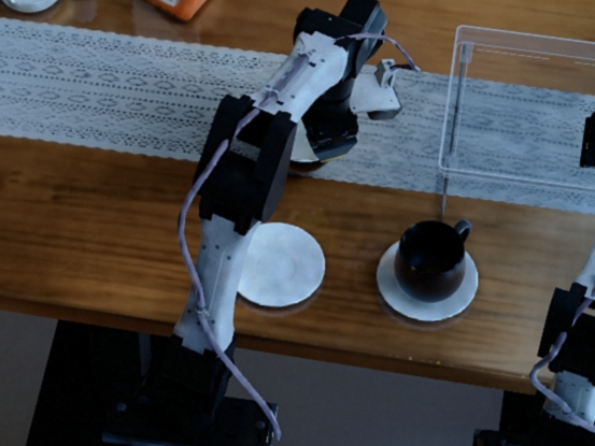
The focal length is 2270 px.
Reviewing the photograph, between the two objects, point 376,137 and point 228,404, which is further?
point 376,137

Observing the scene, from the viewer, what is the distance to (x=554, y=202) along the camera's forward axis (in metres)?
3.048

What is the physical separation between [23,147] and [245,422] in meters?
0.526

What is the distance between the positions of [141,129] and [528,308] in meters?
0.585

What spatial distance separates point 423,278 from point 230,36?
51.9 centimetres

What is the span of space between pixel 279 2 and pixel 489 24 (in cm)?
29.9

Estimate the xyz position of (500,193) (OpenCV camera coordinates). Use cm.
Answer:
(27.4, -3.9, 305.3)

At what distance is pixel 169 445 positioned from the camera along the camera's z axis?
2823 mm

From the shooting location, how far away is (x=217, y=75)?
3150 millimetres

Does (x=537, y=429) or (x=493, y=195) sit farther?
(x=493, y=195)

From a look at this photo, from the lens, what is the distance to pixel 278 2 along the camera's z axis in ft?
10.580

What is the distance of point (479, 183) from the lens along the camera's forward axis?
10.046 ft

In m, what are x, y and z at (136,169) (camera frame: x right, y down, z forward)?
(-0.218, -0.073, 3.060)

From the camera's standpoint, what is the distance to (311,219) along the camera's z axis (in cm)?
302.3

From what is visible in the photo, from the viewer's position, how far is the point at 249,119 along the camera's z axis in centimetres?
258.5

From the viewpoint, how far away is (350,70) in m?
2.761

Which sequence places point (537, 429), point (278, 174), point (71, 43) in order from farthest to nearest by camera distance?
1. point (71, 43)
2. point (537, 429)
3. point (278, 174)
